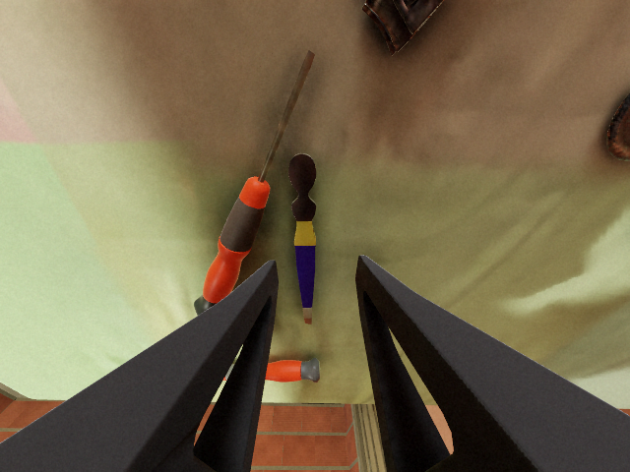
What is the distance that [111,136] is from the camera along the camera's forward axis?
0.251 feet

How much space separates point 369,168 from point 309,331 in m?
0.120

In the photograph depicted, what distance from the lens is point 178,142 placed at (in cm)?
7.8

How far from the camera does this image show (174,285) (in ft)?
0.396

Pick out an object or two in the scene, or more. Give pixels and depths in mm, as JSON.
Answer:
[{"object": "orange screwdriver", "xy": [231, 249], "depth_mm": 88}]

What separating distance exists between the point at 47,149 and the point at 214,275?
0.078 m

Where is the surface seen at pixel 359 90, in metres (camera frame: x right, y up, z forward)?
(0.015, 0.050, 0.069)

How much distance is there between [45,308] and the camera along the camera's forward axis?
0.131 meters

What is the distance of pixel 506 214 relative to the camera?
9.7 centimetres

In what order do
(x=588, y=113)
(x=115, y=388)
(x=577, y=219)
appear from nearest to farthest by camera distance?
(x=115, y=388) → (x=588, y=113) → (x=577, y=219)

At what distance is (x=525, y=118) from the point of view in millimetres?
74

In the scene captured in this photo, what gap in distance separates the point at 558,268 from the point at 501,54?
0.122 meters

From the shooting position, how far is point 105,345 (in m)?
0.156

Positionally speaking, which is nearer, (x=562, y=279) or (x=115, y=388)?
(x=115, y=388)

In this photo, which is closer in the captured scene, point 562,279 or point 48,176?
point 48,176

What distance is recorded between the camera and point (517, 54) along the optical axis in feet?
0.212

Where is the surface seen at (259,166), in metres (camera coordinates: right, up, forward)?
(-0.023, 0.028, 0.083)
